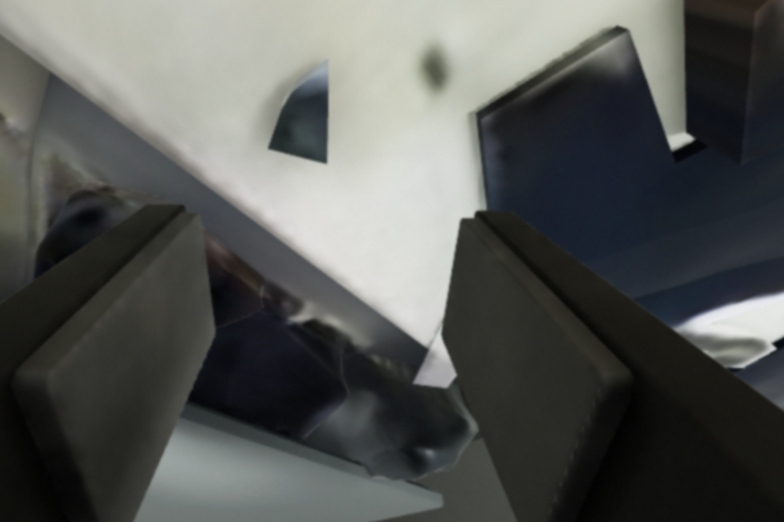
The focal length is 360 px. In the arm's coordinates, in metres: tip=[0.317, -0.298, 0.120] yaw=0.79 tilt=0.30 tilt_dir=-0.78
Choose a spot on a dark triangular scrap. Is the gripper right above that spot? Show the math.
Dark triangular scrap: pixel (308, 99)
Going straight down, the gripper lands at: (332, 133)
Offset right in the image ~ -0.007 m
Offset up in the image ~ 0.014 m
Image right, in the arm's axes = (cos(yaw), sin(yaw)) = (cos(0.79), sin(0.79)) = (0.704, 0.710)
Image up, in the arm's axes = (-sin(yaw), cos(yaw)) = (-0.710, 0.704)
Move = offset right * image right + offset up * image up = -0.007 * (0.704, 0.710) + 0.014 * (-0.710, 0.704) = (-0.015, 0.005) m
Target = tip + move = (0.317, -0.298) + (-0.015, 0.005) = (0.302, -0.293) m
Distance to move = sqrt((-0.015)**2 + 0.005**2) = 0.016 m
Lined up (within 0.02 m)? 0.016 < 0.02, so yes
